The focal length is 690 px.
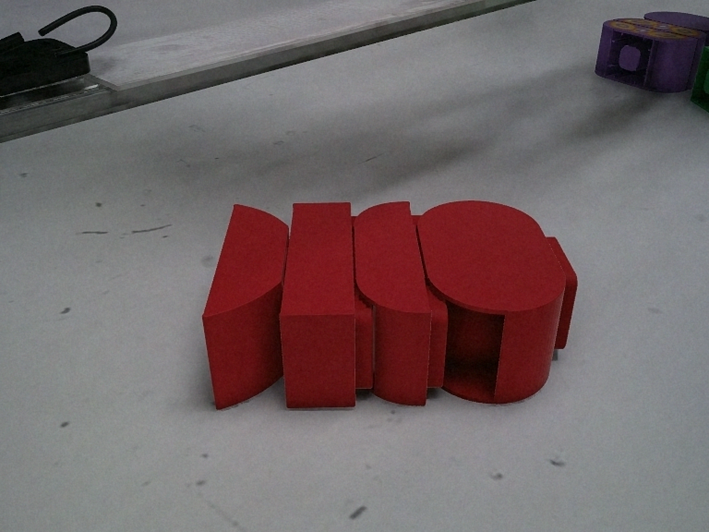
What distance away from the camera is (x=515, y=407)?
0.192m

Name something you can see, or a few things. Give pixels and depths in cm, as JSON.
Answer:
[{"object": "long red toy brick", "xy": [313, 319], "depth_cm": 17.6}, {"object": "purple toy brick", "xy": [623, 55], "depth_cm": 43.9}]

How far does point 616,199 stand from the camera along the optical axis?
0.991 ft

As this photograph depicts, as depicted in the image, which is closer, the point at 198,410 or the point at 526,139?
the point at 198,410

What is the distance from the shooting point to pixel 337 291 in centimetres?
18.4

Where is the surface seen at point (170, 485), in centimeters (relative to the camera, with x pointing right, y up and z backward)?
(-4.5, -5.4, -16.9)

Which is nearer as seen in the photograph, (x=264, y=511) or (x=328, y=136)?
(x=264, y=511)

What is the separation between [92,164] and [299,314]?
8.26 inches

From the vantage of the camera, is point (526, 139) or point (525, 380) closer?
point (525, 380)

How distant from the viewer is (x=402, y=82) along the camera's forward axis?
1.481 ft

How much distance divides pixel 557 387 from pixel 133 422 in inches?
4.69

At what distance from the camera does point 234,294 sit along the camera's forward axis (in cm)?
18.3

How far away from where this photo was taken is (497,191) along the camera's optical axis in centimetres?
31.0

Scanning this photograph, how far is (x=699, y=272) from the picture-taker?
25.1cm

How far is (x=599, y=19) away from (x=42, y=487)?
0.589 metres

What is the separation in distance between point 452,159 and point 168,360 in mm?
187

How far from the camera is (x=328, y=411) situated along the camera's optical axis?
19.1cm

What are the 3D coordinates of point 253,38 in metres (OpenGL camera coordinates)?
(-0.079, 0.177, -0.537)
